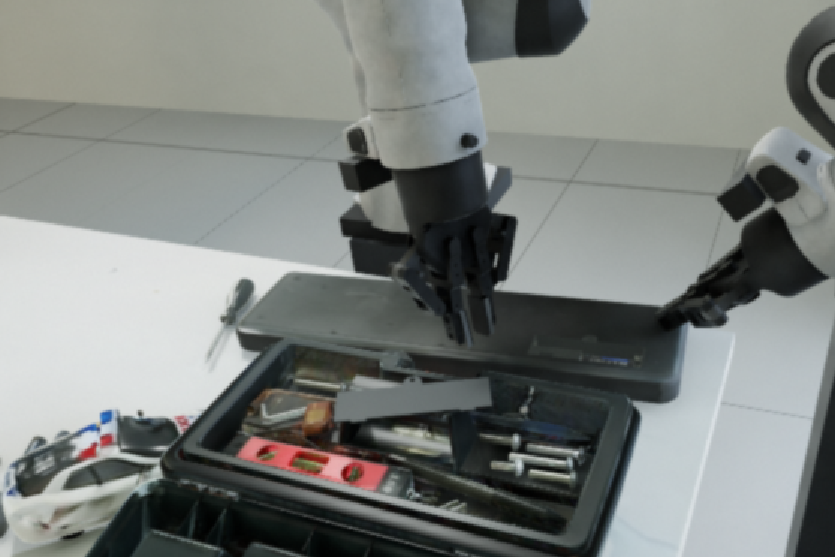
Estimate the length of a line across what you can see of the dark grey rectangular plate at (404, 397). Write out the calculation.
Actual size ≈ 10.7 cm
Endpoints: (335, 404), (488, 389)
Size in pixels = sqrt((488 - 335)^2 + (404 - 389)^2) = 154 px
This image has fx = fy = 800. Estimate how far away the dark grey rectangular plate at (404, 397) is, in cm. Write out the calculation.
Distance from the camera = focal length * actual size / size in pixels = 800 * 10.7 / 154 = 55.6 cm
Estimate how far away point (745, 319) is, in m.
2.22
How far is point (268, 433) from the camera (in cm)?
60.5
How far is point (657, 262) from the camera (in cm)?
250.9
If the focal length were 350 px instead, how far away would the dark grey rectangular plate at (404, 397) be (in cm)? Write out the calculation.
Distance from the camera = focal length * actual size / size in pixels = 350 * 10.7 / 154 = 24.3 cm
